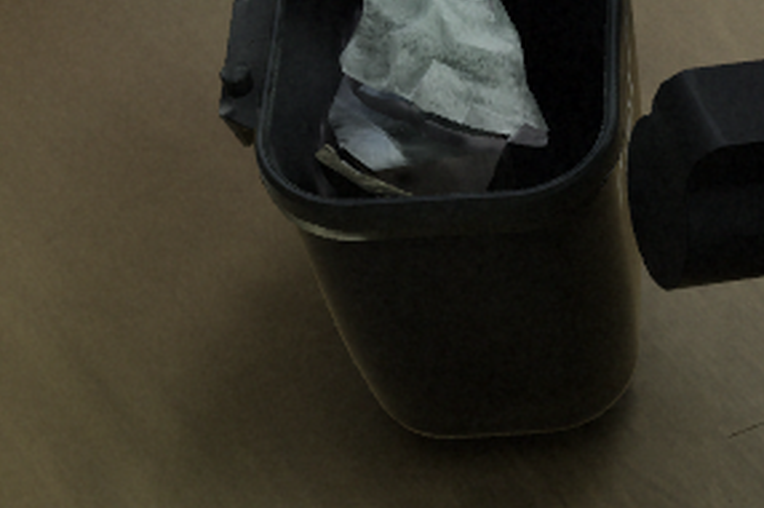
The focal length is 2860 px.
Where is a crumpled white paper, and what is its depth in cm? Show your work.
Position in the image: (468, 52)
Opposite edges: (347, 43), (525, 78)
Span in pixels = sqrt((525 - 347)^2 + (78 - 43)^2) = 181 px
True span ≈ 6.6 cm
Depth = focal length * true span / span in pixels = 2860 * 6.6 / 181 = 104.3 cm
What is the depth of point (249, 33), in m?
1.024
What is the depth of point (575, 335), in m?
1.038
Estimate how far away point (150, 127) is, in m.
1.212
